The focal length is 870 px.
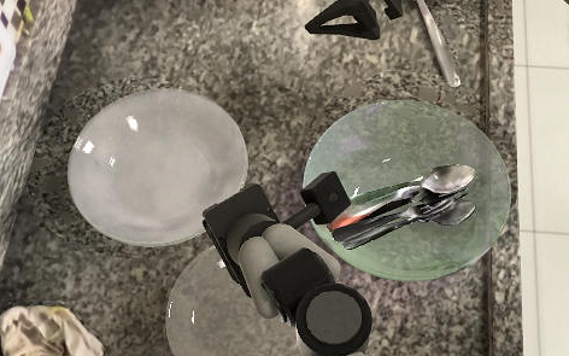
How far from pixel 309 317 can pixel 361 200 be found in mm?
338

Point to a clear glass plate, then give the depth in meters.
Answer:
[157,182], 1.099 meters

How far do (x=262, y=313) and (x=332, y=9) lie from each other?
342 millimetres

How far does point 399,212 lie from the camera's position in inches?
41.04

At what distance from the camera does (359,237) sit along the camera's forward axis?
101.6 centimetres

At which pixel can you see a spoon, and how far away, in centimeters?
(434,179), 106.7 centimeters

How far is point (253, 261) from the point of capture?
79.9 centimetres

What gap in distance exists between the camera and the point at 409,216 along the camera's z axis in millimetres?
1047

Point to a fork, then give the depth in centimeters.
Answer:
(363, 226), 102.1 centimeters

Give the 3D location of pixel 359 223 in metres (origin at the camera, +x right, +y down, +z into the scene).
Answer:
(0.089, 0.054, 1.023)

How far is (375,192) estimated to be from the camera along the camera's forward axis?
40.96 inches

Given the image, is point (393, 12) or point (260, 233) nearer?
point (260, 233)

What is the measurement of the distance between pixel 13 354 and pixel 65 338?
6.1 centimetres

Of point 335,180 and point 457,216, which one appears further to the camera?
point 457,216

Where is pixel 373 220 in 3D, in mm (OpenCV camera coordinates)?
(105, 50, 1029)

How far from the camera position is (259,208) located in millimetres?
873

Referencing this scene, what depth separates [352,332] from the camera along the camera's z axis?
2.335 feet

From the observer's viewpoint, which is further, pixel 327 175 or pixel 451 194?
pixel 451 194

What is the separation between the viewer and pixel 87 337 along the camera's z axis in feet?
3.301

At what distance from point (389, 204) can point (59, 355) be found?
42.6cm
